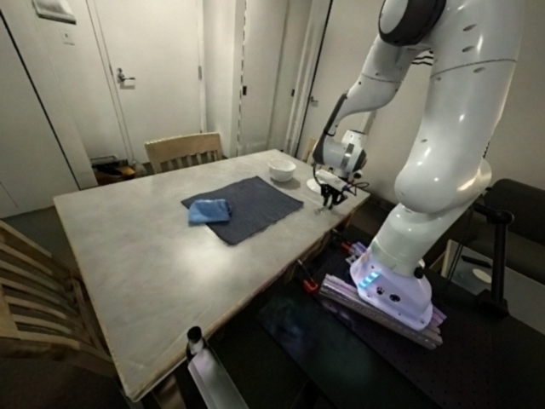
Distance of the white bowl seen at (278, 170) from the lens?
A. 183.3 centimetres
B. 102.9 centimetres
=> B
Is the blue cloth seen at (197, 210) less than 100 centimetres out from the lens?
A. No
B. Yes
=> B
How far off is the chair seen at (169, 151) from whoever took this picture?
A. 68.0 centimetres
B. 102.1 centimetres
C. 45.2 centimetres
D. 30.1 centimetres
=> B
